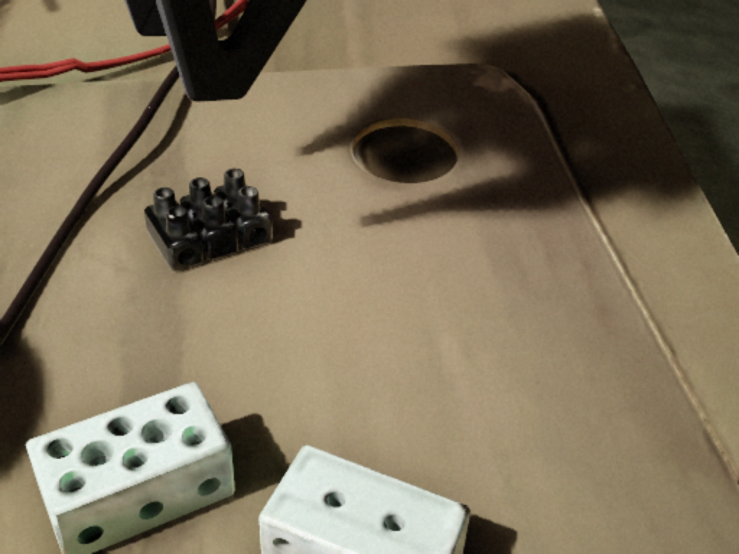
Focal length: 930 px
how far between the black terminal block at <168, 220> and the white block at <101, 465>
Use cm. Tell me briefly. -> 8.5 centimeters
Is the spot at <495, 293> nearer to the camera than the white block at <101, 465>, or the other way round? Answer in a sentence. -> The white block at <101, 465> is nearer the lens.
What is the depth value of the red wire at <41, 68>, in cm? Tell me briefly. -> Maybe 32.4 centimeters.
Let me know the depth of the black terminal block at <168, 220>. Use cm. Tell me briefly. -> About 25.4 centimeters.
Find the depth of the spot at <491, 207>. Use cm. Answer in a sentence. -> The camera is 29.1 centimeters from the spot at <491, 207>.
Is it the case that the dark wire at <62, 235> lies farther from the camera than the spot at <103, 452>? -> yes
